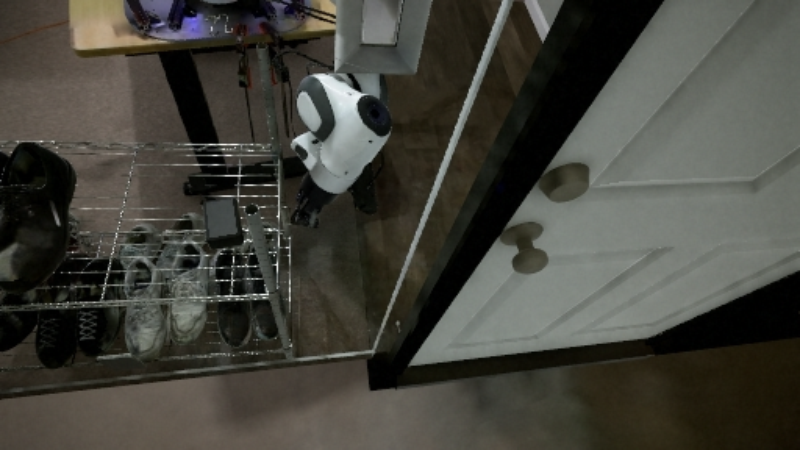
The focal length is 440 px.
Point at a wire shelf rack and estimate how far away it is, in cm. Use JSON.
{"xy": [260, 246], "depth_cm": 75.0}
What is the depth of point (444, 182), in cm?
188.8
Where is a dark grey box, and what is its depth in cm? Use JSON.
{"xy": [221, 214], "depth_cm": 95.2}
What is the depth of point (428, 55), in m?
2.286
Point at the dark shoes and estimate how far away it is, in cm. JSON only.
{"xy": [239, 333], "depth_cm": 124.6}
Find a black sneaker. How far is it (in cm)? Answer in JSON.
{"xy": [44, 199], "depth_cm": 88.3}
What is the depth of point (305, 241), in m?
1.642
